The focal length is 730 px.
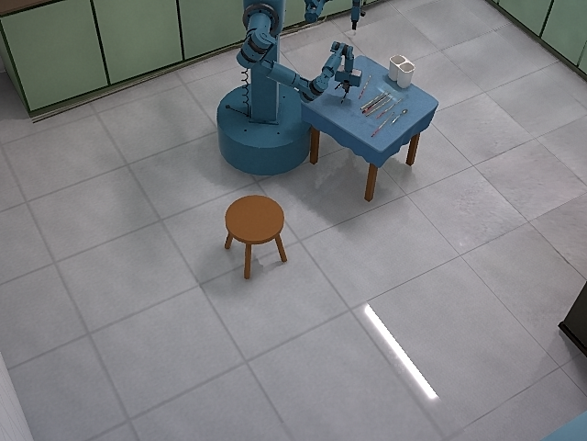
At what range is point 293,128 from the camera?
4.126 m

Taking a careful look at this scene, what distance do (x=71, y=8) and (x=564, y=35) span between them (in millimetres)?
3166

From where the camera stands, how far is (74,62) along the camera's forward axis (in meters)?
4.403

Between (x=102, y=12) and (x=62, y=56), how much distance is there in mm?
356

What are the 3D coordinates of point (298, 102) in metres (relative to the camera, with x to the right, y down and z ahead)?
(0.030, -0.690, 4.264)

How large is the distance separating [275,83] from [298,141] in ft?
1.190

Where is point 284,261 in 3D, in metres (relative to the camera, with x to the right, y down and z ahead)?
(-0.046, 0.217, 3.878)

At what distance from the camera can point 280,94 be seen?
430.5 centimetres

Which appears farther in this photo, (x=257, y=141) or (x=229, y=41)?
(x=229, y=41)

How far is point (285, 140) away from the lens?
159.95 inches

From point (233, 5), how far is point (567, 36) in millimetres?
2226

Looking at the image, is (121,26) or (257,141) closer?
(257,141)

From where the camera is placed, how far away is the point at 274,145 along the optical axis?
4.033 metres

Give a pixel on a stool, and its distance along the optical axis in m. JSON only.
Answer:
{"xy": [247, 214], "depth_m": 3.689}

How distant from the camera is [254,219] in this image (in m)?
3.671

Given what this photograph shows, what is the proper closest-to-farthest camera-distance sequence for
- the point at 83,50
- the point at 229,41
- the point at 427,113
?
the point at 427,113 < the point at 83,50 < the point at 229,41

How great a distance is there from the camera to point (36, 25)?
410.0 cm

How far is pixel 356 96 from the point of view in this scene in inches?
157.06
